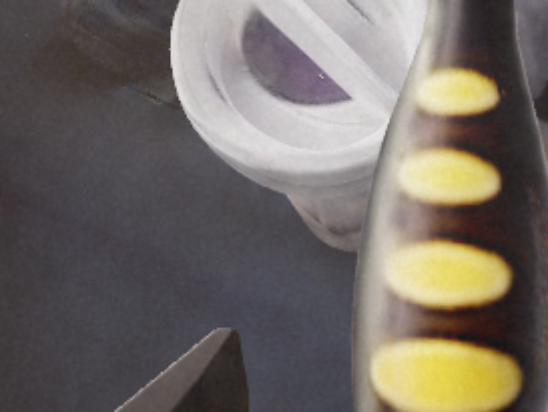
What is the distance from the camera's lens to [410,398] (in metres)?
0.12

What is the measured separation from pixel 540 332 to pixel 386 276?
2.4 centimetres

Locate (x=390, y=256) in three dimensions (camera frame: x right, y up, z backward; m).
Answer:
(0.018, -0.008, -0.125)

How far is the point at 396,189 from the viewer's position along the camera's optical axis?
12.8 cm

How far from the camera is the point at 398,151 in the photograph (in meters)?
0.13

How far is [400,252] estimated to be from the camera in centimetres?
12.4

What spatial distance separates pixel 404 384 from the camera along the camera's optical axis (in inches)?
4.66

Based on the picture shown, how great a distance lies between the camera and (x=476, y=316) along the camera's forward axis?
11.6 centimetres

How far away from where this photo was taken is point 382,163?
0.441ft

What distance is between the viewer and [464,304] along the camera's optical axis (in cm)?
11.7

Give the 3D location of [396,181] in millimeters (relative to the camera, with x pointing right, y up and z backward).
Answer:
(19, 4, -129)

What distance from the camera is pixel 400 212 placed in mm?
126

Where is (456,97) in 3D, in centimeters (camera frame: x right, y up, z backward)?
(2.9, 1.7, -12.9)

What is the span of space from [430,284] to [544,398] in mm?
24
